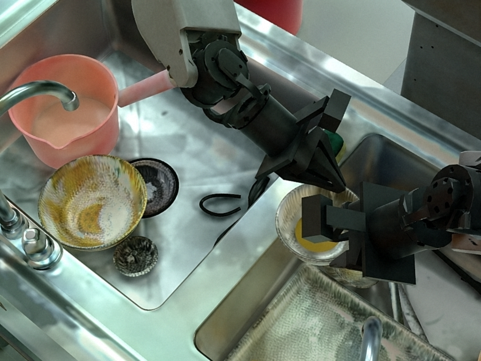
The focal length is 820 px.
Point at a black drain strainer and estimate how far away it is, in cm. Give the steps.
Location: (131, 262)
Edges: (113, 256), (158, 256)
Size in the image = 158 - 113 = 45 px
Real size ≈ 7.1 cm
Depth = focal length * real size / size in the image = 820 * 7.1 / 45 = 129.4 cm
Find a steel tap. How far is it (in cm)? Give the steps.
Location: (373, 329)
Edges: (362, 338), (381, 339)
Size in the image = sqrt((381 - 362)^2 + (339 - 338)^2) = 19 px
Real size ≈ 1.8 cm
Depth = focal length * real size / size in the image = 820 * 1.8 / 19 = 77.7 cm
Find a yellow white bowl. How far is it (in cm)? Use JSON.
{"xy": [111, 205], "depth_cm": 135.4}
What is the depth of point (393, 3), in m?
2.330
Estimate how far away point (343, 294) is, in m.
1.195
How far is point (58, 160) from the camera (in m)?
1.355
